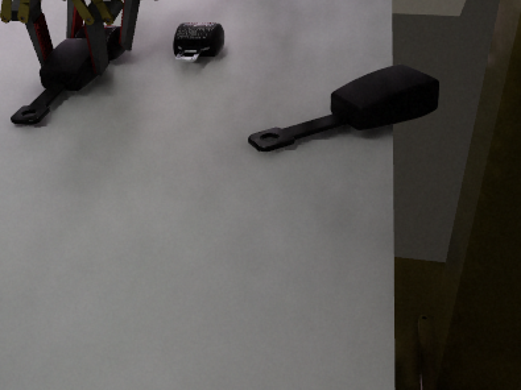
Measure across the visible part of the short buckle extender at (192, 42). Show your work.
Physical span ~ 5.7 cm
Endpoints: (172, 42), (224, 42)
Span in pixels = 224 - 172 = 52 px
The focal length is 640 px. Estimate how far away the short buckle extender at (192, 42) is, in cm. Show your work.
Depth = focal length * physical span / span in pixels = 640 * 5.7 / 52 = 70.2 cm
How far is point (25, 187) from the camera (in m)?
0.477
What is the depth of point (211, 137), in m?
0.529
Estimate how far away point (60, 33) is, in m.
0.820
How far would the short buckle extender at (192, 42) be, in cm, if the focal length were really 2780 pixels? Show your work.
Depth = focal length * physical span / span in pixels = 2780 * 5.7 / 52 = 304.7 cm
